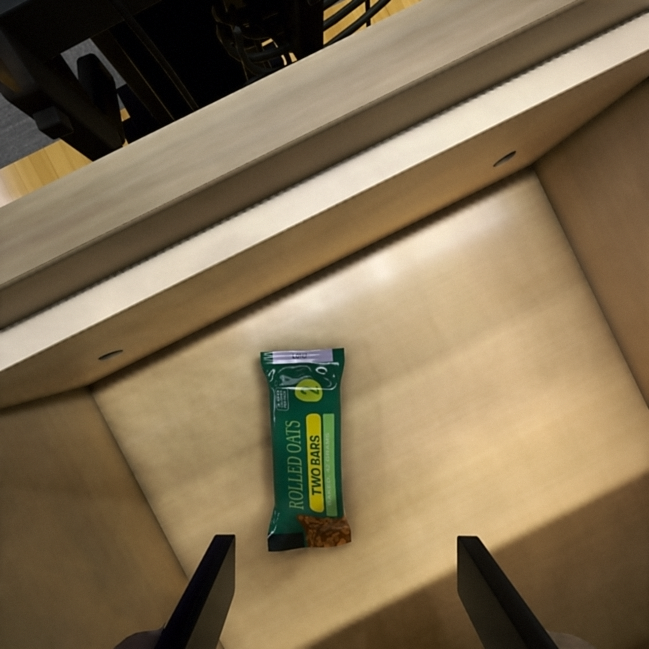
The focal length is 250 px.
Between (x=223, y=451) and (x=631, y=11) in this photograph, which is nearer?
(x=631, y=11)

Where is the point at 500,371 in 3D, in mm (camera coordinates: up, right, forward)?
(-33, 123, 176)

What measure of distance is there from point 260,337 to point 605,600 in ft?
1.007

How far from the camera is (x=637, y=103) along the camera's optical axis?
0.390 feet

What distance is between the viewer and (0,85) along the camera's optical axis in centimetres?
15.0

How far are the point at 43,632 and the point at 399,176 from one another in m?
0.230

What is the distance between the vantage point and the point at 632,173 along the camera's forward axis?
0.131 m

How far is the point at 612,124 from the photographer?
5.10 inches

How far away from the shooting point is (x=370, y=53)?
0.216ft

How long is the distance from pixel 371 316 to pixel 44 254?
5.99 inches

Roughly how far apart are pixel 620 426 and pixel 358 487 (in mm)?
190

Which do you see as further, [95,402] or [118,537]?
[95,402]

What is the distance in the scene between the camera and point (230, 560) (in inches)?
3.32

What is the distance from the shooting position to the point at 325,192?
0.274 feet

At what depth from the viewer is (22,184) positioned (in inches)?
33.71

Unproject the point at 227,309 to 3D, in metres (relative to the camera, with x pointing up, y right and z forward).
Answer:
(0.009, -0.059, 0.154)

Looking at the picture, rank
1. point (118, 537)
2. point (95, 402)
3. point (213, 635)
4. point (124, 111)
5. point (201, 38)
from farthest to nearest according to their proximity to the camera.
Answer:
point (124, 111) → point (201, 38) → point (95, 402) → point (118, 537) → point (213, 635)
